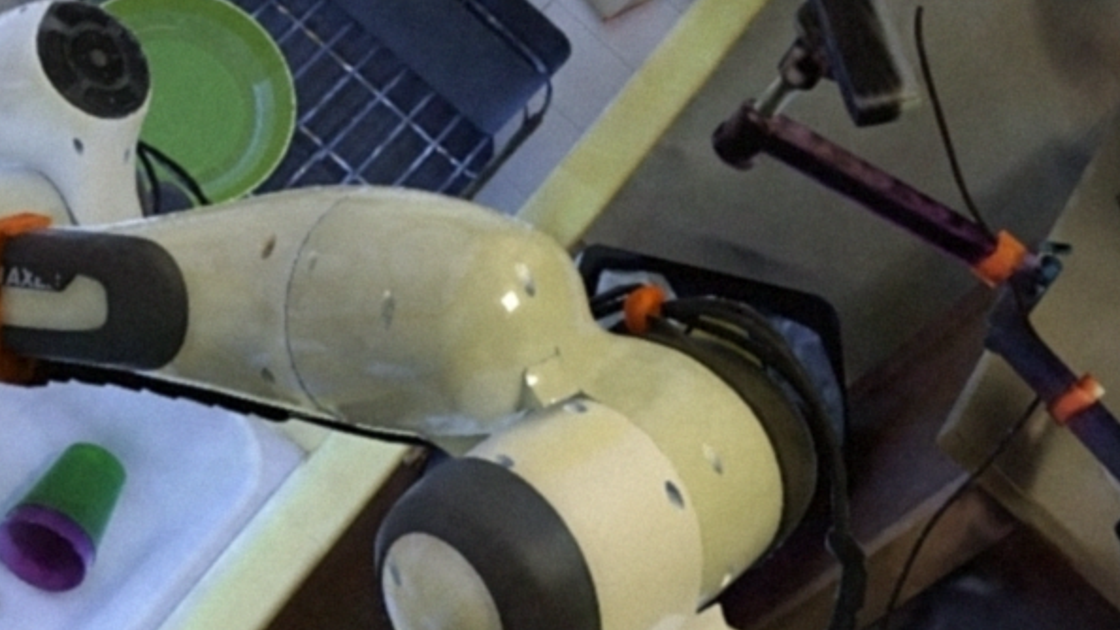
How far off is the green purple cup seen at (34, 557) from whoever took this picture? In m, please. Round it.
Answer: 1.7 m
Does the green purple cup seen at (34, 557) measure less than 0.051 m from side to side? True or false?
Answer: false
